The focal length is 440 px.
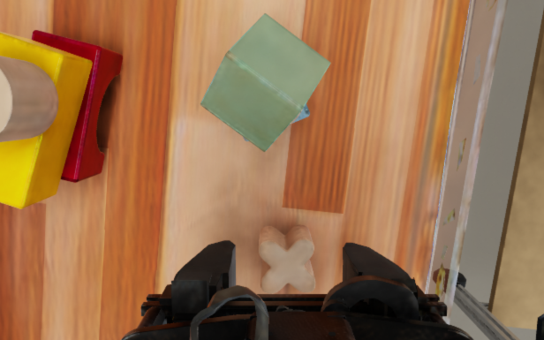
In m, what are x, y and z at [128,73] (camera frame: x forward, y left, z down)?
(0.216, 0.070, -0.047)

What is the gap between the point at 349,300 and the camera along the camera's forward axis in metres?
0.133

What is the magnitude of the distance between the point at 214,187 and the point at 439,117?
118 millimetres

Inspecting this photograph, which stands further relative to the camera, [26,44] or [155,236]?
[155,236]

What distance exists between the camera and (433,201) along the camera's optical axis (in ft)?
0.739

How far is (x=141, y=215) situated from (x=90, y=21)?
0.098 meters

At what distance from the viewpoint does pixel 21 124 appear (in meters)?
0.140

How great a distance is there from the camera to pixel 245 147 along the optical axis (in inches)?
8.70

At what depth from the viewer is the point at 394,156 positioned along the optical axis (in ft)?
0.728

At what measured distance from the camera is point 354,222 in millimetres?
227

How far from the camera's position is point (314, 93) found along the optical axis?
0.217 m

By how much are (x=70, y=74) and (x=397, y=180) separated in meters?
0.157

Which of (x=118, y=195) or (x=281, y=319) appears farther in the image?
(x=118, y=195)

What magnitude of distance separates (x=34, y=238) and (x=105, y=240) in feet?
0.121

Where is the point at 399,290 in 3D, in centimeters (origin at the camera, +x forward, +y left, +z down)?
(13.3, -3.8, 3.6)

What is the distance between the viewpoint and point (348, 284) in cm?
13.2

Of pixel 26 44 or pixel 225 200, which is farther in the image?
pixel 225 200
